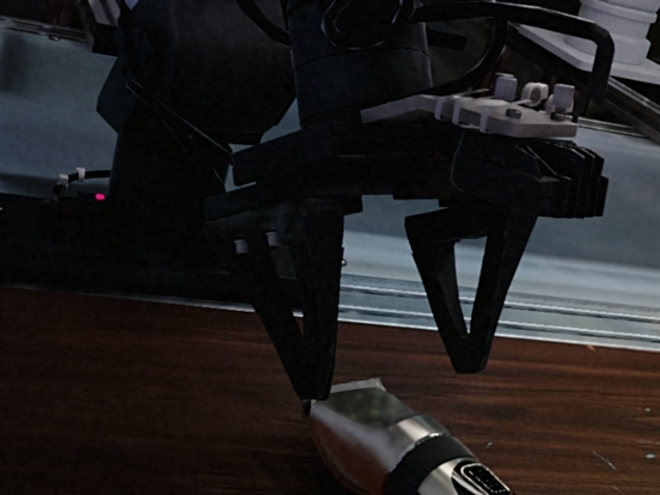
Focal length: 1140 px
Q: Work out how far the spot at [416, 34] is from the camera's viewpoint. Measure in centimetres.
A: Its depth is about 46.5 cm.
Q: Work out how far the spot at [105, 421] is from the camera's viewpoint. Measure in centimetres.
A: Its depth is about 49.0 cm.
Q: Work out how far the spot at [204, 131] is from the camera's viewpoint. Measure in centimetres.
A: Its depth is about 60.6 cm.
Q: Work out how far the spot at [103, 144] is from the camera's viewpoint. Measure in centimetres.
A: Its depth is about 81.4 cm.
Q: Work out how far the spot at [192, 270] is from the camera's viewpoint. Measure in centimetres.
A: Its depth is about 62.0 cm.
